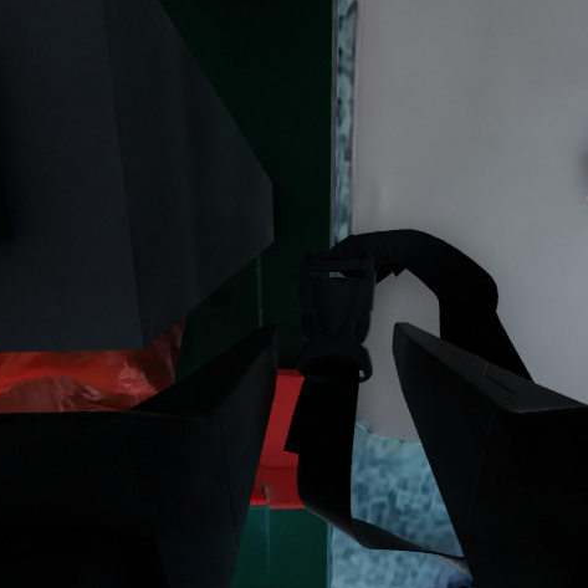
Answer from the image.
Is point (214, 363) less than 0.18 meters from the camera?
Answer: yes
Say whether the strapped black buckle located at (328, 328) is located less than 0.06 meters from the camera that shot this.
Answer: no
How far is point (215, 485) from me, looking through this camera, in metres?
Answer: 0.057 meters
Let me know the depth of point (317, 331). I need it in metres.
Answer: 0.109 meters
